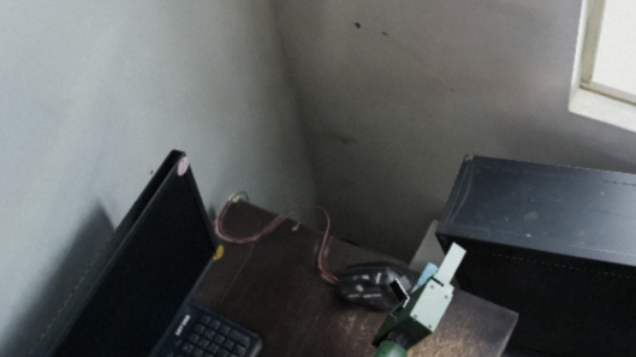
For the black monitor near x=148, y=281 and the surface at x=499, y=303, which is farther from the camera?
The surface at x=499, y=303, it's more distant.

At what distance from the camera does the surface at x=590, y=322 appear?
Roughly 1.79 m.

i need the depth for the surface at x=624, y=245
About 1.61 m.

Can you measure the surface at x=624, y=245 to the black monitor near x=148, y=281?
I get 0.74 m.

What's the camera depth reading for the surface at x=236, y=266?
It's 1.87 m away.

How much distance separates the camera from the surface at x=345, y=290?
1.79 m or so.

